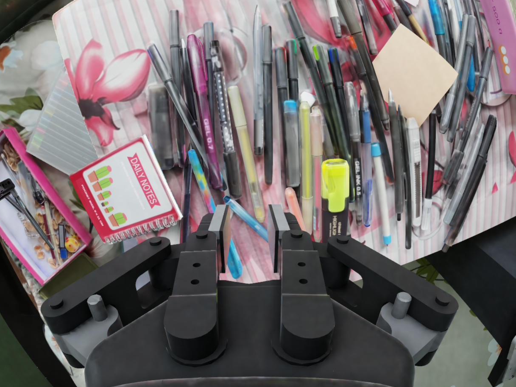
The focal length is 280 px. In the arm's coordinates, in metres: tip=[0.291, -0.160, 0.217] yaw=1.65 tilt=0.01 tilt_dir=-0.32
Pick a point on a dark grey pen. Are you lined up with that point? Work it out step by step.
Dark grey pen: at (361, 68)
Where the gripper would land: (249, 171)
Gap right in the image ≈ 0.107 m
Gap up in the image ≈ 0.105 m
Image right, in the arm's axes = (cos(yaw), sin(yaw)) = (cos(1.65), sin(1.65)) = (-0.079, 0.997)
Image up, in the arm's axes = (-sin(yaw), cos(yaw)) = (-0.997, -0.079)
Move = gap right × image right + gap up × image up = 0.107 × (-0.079, 0.997) + 0.105 × (-0.997, -0.079) = (-0.113, 0.098) m
Target = tip + move = (0.291, -0.160) + (-0.113, 0.098) = (0.178, -0.062) m
Distance to move = √((-0.113)² + 0.098²) = 0.150 m
Lined up (within 0.02 m)? 0.150 ≥ 0.02, so no
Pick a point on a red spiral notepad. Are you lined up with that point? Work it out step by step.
Red spiral notepad: at (136, 206)
Where the gripper would land: (249, 171)
Gap right in the image ≈ -0.119 m
Gap up in the image ≈ -0.034 m
Image right, in the arm's axes = (cos(yaw), sin(yaw)) = (cos(1.65), sin(1.65)) = (-0.079, 0.997)
Image up, in the arm's axes = (-sin(yaw), cos(yaw)) = (-0.997, -0.079)
Move = gap right × image right + gap up × image up = -0.119 × (-0.079, 0.997) + (-0.034) × (-0.997, -0.079) = (0.043, -0.116) m
Target = tip + move = (0.291, -0.160) + (0.043, -0.116) = (0.334, -0.276) m
Distance to move = √(0.043² + (-0.116)²) = 0.124 m
Lined up (within 0.02 m)? 0.124 ≥ 0.02, so no
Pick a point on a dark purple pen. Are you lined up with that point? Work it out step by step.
Dark purple pen: at (184, 198)
Where the gripper would land: (249, 171)
Gap right in the image ≈ -0.065 m
Gap up in the image ≈ -0.027 m
Image right, in the arm's axes = (cos(yaw), sin(yaw)) = (cos(1.65), sin(1.65)) = (-0.079, 0.997)
Image up, in the arm's axes = (-sin(yaw), cos(yaw)) = (-0.997, -0.079)
Move = gap right × image right + gap up × image up = -0.065 × (-0.079, 0.997) + (-0.027) × (-0.997, -0.079) = (0.032, -0.063) m
Target = tip + move = (0.291, -0.160) + (0.032, -0.063) = (0.323, -0.223) m
Distance to move = √(0.032² + (-0.063)²) = 0.071 m
Lined up (within 0.02 m)? 0.071 ≥ 0.02, so no
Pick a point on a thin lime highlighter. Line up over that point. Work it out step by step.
Thin lime highlighter: at (307, 174)
Where the gripper would land: (249, 171)
Gap right in the image ≈ 0.056 m
Gap up in the image ≈ -0.001 m
Image right, in the arm's axes = (cos(yaw), sin(yaw)) = (cos(1.65), sin(1.65)) = (-0.079, 0.997)
Image up, in the arm's axes = (-sin(yaw), cos(yaw)) = (-0.997, -0.079)
Move = gap right × image right + gap up × image up = 0.056 × (-0.079, 0.997) + (-0.001) × (-0.997, -0.079) = (-0.003, 0.056) m
Target = tip + move = (0.291, -0.160) + (-0.003, 0.056) = (0.288, -0.104) m
Distance to move = √((-0.003)² + 0.056²) = 0.056 m
Lined up already (within 0.02 m)? 0.056 ≥ 0.02, so no
